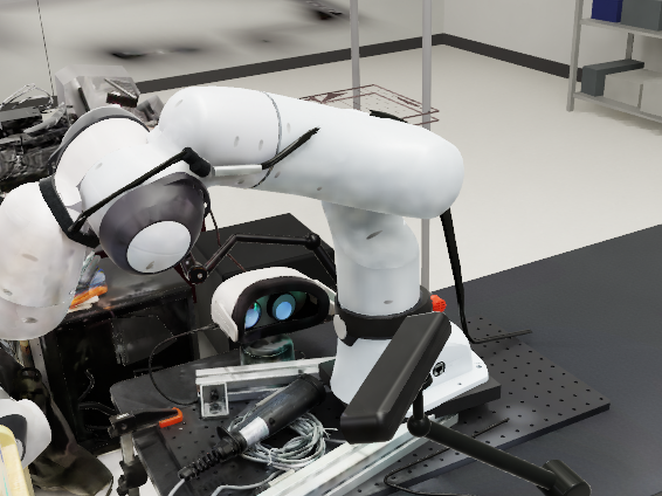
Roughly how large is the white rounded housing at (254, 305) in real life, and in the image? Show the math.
True size ≈ 19.8 cm
Opposite edges: (211, 315), (328, 288)
Apparent size = √((328 − 211)² + (315 − 288)²) = 120 px
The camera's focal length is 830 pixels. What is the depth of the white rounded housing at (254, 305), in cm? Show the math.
Distance = focal length × true size / apparent size = 830 × 19.8 / 120 = 136.9 cm
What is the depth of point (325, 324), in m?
1.485
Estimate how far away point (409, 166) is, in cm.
94.1
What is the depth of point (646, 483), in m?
1.059
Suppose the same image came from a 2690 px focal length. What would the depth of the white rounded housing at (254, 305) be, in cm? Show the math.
Distance = focal length × true size / apparent size = 2690 × 19.8 / 120 = 443.9 cm
